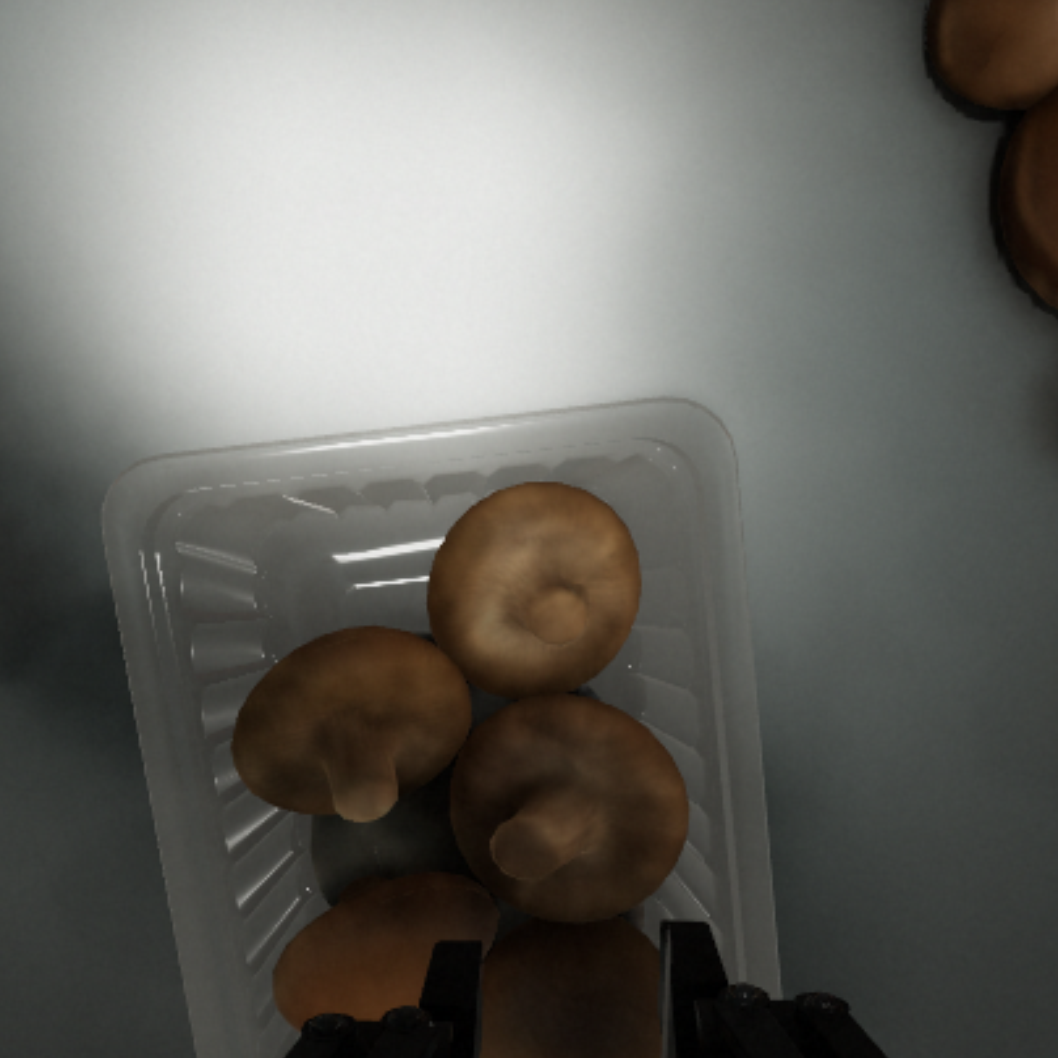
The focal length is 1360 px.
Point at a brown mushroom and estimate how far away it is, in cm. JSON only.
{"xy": [601, 789], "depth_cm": 27.9}
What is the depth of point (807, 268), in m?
0.29
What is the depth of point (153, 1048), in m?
0.32
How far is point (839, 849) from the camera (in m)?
0.32
